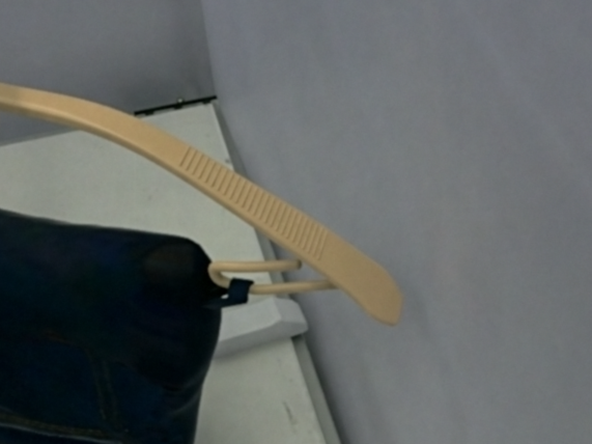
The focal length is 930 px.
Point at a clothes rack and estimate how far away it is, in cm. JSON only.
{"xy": [255, 329], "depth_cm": 73.9}
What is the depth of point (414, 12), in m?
0.39
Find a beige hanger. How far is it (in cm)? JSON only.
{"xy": [186, 165], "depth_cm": 39.8}
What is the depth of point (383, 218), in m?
0.53
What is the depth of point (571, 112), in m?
0.27
